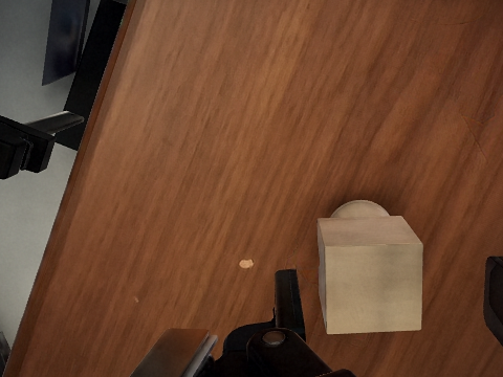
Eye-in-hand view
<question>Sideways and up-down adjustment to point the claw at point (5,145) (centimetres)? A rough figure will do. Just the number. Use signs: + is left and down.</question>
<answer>18, -2</answer>
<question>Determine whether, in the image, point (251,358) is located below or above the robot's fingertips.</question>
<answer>below</answer>
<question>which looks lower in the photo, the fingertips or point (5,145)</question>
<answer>the fingertips</answer>
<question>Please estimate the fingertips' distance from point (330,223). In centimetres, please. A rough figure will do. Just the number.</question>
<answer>3</answer>
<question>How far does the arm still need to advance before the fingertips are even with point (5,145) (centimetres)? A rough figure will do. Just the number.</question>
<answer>15</answer>
